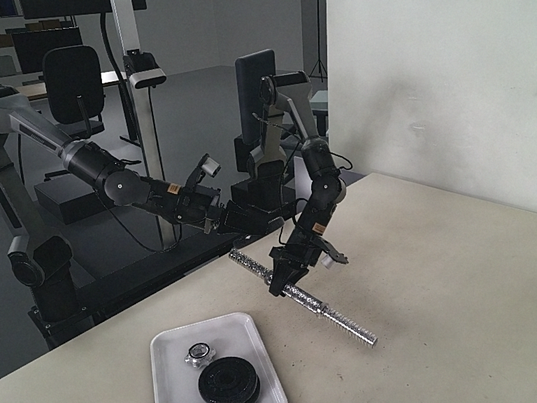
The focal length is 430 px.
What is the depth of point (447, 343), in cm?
77.4
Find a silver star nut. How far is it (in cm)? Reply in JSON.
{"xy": [192, 361], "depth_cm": 75.9}
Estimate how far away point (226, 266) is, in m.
1.050
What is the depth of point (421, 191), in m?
1.354
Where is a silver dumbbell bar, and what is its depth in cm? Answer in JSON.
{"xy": [331, 314], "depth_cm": 79.1}
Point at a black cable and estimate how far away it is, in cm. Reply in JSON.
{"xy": [116, 70], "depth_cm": 96.5}
